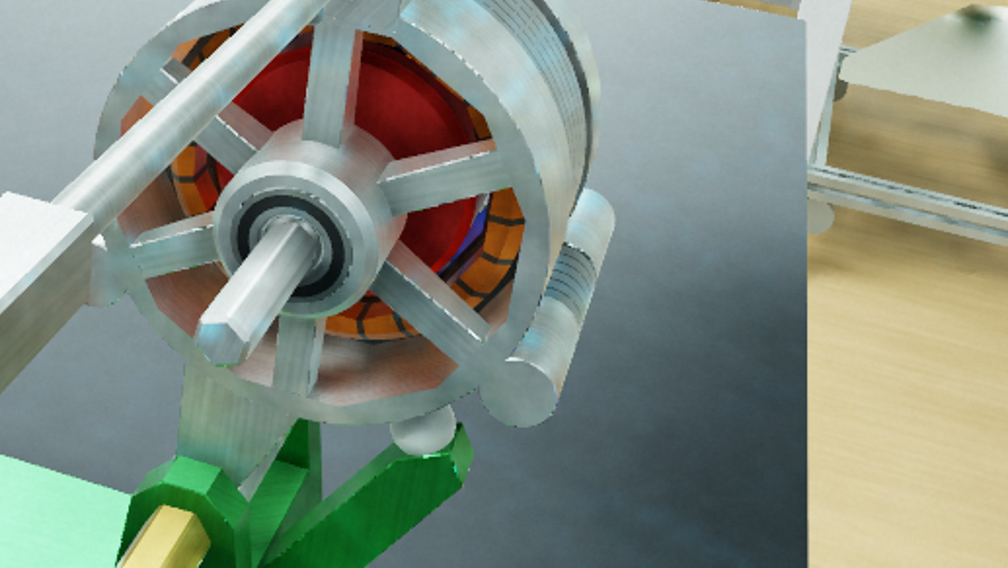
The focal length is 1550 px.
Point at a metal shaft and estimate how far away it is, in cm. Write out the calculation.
Location: (213, 336)
Endpoints: (234, 274), (280, 308)
Apparent span = √((280 − 234)² + (308 − 274)²) = 57 px
Real span ≈ 1.0 cm
Distance from the camera = focal length × real span / apparent span = 1550 × 1.0 / 57 = 27.2 cm
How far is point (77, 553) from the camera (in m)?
0.442
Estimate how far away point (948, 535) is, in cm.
169.9
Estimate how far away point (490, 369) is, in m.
0.309
